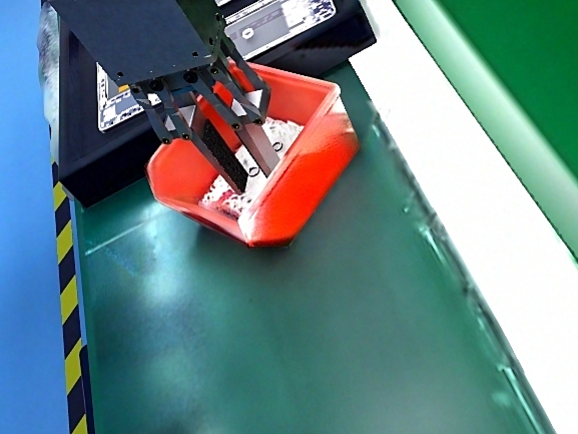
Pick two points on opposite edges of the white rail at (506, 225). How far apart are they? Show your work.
Actual size ≈ 6.0 cm
Edges: (459, 251), (538, 208)
Apparent size = sqrt((538 - 459)^2 + (251 - 208)^2) = 90 px
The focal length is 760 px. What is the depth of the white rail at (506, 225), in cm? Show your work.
Distance from the camera = focal length * actual size / apparent size = 760 * 6.0 / 90 = 50.7 cm
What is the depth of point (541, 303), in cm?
48.1
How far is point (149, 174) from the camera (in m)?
0.639
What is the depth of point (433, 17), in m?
0.739
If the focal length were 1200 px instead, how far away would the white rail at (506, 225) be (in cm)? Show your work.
Distance from the camera = focal length * actual size / apparent size = 1200 * 6.0 / 90 = 80.0 cm
